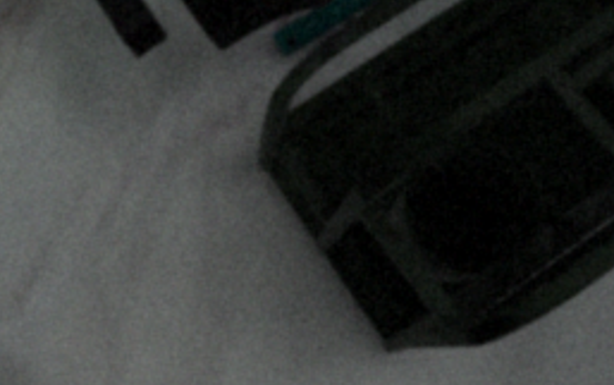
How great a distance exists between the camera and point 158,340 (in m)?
0.61

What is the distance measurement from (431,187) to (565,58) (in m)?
0.16

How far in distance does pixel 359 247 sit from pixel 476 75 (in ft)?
0.57

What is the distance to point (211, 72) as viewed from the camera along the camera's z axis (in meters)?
0.65

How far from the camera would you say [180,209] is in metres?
0.63

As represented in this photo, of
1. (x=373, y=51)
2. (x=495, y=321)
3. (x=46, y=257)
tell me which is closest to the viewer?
(x=495, y=321)

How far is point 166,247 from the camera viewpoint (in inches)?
24.46

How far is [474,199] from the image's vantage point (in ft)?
1.75

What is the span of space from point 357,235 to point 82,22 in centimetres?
29.4

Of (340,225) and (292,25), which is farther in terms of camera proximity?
(292,25)

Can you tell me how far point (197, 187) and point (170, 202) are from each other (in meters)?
0.02

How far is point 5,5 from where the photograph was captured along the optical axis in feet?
2.12

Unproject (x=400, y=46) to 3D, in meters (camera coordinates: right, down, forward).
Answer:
(0.068, -0.108, 0.580)

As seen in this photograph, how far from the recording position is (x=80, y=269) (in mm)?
611

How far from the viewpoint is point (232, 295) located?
2.032ft

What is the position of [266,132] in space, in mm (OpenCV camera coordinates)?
(-28, -42, 543)

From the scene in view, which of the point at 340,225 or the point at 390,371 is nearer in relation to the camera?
the point at 340,225
